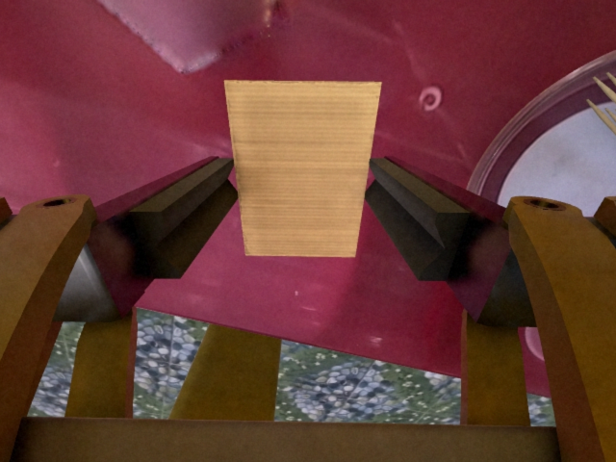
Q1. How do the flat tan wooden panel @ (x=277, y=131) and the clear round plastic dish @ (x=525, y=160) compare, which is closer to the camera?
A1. The flat tan wooden panel

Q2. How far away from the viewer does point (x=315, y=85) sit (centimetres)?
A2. 10.1 centimetres

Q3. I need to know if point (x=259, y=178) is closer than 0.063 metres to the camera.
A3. No

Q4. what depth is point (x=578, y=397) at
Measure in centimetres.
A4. 1.7 centimetres

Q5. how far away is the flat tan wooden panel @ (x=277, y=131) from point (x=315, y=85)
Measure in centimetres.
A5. 2.4 centimetres

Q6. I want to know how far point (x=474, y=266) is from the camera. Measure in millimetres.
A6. 56 millimetres

